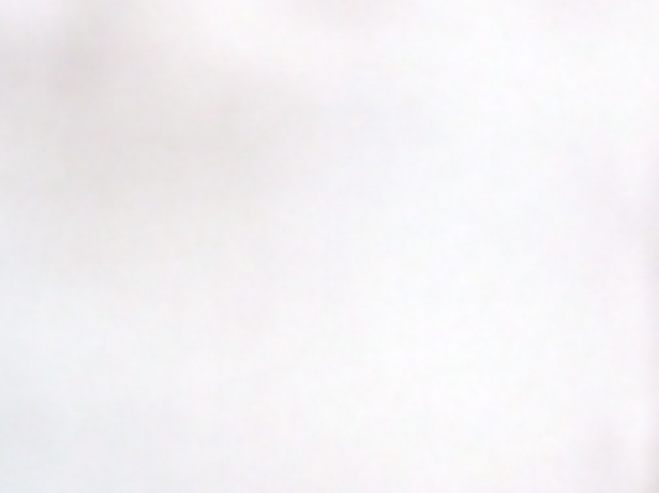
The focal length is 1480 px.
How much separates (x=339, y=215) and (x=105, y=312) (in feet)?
0.051

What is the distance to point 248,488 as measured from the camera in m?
0.092

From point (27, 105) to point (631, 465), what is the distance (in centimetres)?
4.3

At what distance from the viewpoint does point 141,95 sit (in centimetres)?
9.1

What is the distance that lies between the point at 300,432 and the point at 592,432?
0.058ft

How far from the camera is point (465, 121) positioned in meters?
0.090

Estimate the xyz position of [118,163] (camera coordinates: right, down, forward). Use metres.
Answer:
(-0.013, -0.005, 0.091)

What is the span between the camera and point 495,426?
9.0cm

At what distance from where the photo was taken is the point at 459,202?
0.295ft

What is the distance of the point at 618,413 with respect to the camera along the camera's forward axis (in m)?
0.090

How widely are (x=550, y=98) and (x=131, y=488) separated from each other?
35mm

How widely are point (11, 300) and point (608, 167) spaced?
3.7 cm

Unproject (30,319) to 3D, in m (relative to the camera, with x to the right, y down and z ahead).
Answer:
(-0.018, 0.004, 0.092)

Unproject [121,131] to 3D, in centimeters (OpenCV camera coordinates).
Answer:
(-1.3, -0.7, 9.1)

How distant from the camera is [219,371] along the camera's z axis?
0.301 feet

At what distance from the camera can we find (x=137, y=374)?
92 millimetres

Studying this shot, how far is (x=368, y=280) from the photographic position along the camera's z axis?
91 mm
